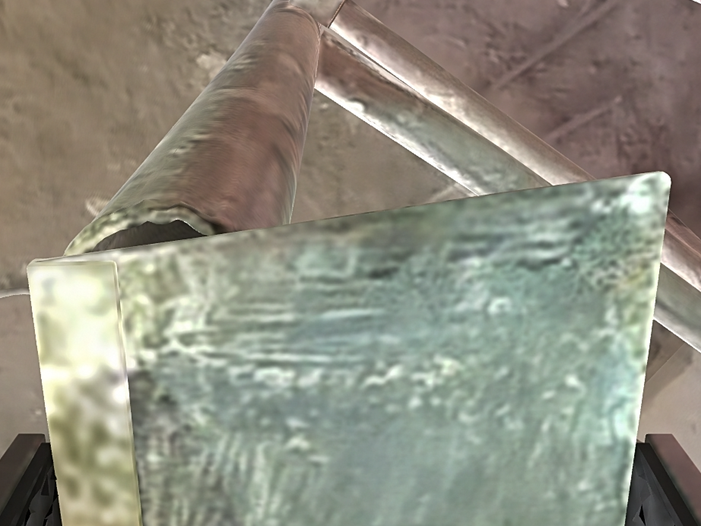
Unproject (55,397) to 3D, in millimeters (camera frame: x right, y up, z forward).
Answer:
(-42, -19, 131)

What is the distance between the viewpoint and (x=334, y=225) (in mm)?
124

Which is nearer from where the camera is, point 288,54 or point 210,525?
point 210,525

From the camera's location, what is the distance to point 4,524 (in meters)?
0.119

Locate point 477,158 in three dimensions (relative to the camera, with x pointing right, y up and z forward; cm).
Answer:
(8.5, 7.1, 62.3)

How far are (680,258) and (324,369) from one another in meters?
0.960

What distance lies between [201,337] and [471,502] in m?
0.049

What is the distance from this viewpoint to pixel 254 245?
125mm

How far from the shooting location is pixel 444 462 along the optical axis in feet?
0.452

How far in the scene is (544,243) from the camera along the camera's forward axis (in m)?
0.126

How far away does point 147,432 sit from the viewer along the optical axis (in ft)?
0.443

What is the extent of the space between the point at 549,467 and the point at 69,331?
73 millimetres

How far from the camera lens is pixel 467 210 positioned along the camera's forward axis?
0.124 m

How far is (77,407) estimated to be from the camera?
0.433 feet

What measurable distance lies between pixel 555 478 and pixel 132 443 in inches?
2.50

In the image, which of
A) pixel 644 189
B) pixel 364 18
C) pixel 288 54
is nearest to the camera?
pixel 644 189

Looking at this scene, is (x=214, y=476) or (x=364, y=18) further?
(x=364, y=18)

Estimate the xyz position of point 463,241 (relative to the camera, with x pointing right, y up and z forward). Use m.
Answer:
(0.015, 0.003, 0.126)

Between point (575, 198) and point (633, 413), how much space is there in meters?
0.035

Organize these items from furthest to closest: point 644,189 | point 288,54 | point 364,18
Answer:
point 364,18, point 288,54, point 644,189

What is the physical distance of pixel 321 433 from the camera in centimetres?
13.6

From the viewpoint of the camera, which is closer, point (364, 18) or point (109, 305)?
point (109, 305)

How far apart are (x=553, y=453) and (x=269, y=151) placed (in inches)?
5.19
